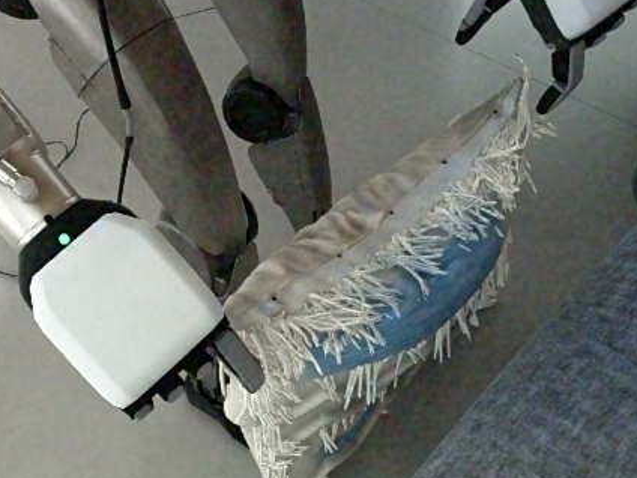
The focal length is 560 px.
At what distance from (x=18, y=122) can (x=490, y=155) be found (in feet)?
1.394

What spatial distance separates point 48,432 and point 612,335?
76.9cm

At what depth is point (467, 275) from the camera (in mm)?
549

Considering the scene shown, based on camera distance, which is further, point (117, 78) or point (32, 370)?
point (32, 370)

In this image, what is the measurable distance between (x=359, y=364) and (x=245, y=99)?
14.70 inches

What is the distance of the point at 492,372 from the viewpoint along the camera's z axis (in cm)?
85.1

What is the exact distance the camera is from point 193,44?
1.726m

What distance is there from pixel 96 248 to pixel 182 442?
0.588 meters

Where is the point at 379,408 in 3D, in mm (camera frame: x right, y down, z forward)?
(60, 202, 708)

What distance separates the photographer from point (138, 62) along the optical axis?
1.394ft

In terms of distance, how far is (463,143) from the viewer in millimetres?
603

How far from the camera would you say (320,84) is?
4.759 feet

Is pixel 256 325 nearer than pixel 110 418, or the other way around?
pixel 256 325

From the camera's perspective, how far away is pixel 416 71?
4.715 ft

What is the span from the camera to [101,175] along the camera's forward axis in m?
1.283

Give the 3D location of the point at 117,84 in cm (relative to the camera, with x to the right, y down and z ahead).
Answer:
(-13.9, -10.6, 36.2)
